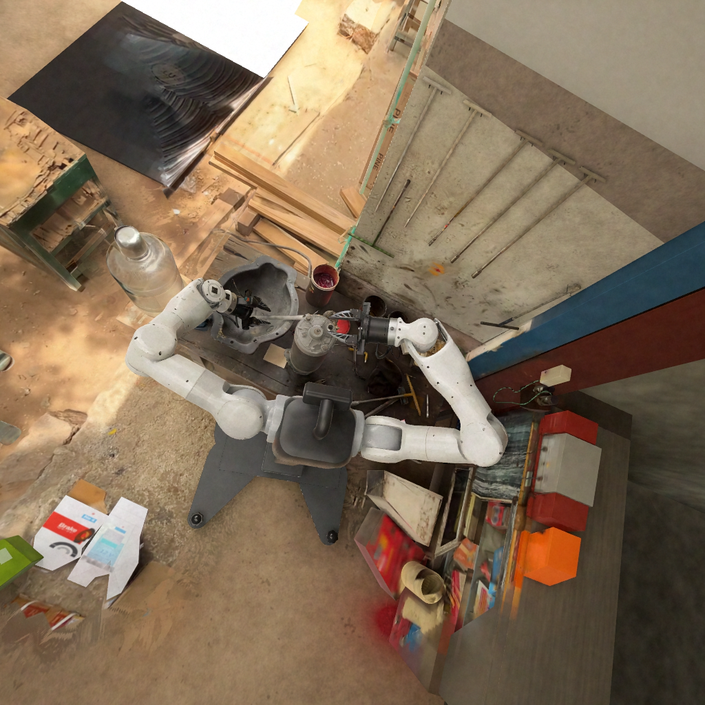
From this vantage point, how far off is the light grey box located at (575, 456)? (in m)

about 1.48 m

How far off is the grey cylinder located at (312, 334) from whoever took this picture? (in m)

about 1.18 m

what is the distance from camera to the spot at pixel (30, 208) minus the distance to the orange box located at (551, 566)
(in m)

about 0.58 m

